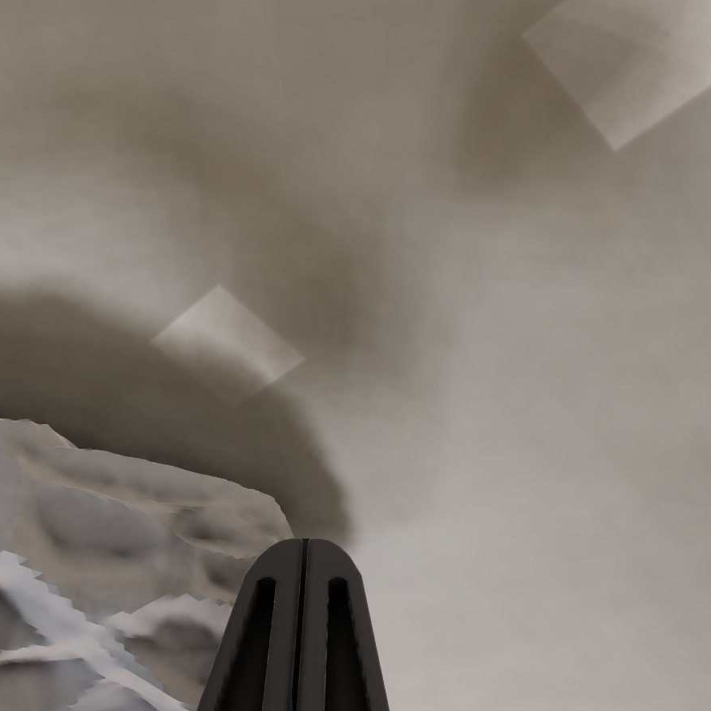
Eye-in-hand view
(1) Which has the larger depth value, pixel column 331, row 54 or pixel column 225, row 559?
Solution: pixel column 225, row 559
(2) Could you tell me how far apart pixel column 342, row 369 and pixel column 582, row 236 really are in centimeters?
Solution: 5
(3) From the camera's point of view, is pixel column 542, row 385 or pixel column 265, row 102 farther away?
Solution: pixel column 542, row 385
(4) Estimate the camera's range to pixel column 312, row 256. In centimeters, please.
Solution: 14
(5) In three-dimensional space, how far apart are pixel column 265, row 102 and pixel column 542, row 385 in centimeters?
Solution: 7
